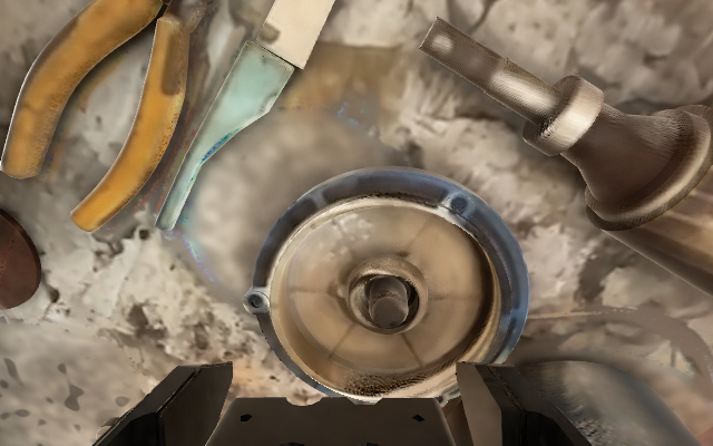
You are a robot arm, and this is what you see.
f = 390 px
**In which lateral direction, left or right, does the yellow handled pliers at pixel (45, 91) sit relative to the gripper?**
left

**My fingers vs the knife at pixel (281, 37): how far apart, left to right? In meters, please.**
left: 0.024 meters

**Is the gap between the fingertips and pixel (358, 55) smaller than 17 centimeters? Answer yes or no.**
yes

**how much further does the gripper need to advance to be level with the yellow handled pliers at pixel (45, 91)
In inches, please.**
approx. 0.3 inches

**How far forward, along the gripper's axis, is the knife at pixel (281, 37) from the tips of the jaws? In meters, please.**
approx. 0.008 meters

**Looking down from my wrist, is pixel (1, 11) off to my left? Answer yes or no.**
yes

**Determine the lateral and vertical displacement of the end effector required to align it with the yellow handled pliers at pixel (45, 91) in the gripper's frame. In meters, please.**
left: 0.112 meters and up: 0.102 meters

